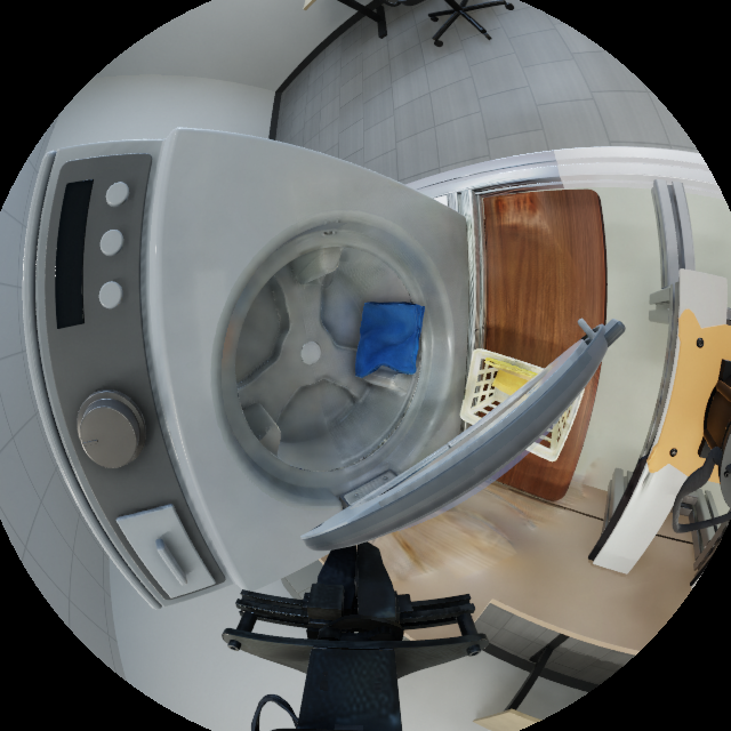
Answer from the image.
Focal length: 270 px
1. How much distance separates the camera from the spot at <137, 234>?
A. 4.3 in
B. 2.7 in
A
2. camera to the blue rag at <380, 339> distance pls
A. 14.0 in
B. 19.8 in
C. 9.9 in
A
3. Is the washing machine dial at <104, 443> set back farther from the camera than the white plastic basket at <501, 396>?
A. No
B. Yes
A
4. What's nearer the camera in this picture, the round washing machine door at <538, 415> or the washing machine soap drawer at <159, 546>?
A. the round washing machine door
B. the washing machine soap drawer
A
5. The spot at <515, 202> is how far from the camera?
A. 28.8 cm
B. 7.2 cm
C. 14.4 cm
A
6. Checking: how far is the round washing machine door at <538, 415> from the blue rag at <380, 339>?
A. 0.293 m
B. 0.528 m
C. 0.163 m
A
